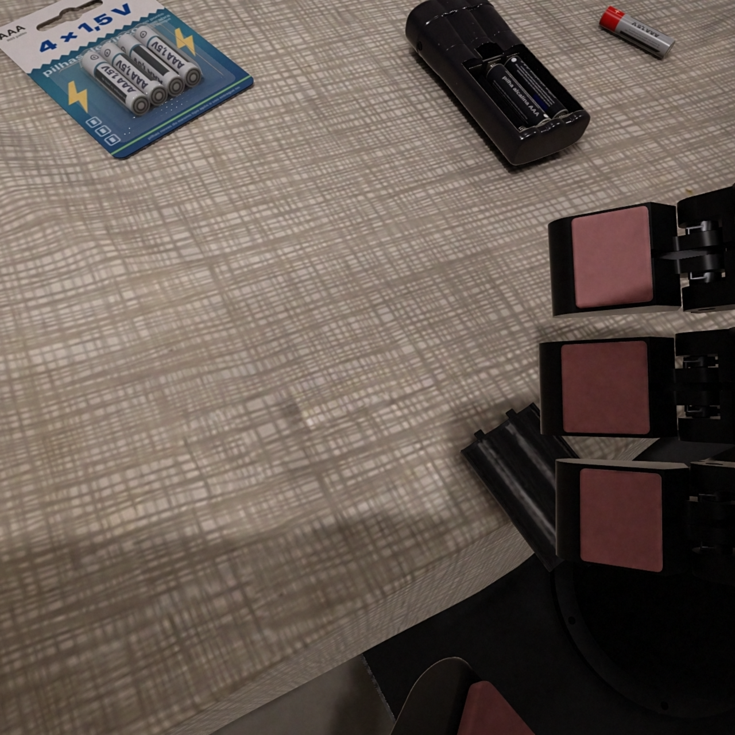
**The black flashlight at <471, 37>: less than 20 cm from camera? Write 1 for yes and 0 for no.**
0

**Pixel <284, 172>: less than 40 cm from camera? Write 1 for yes and 0 for no.**
1

**The dark battery at <520, 107>: less than 37 cm from camera? Write 1 for yes and 0 for no.**
1

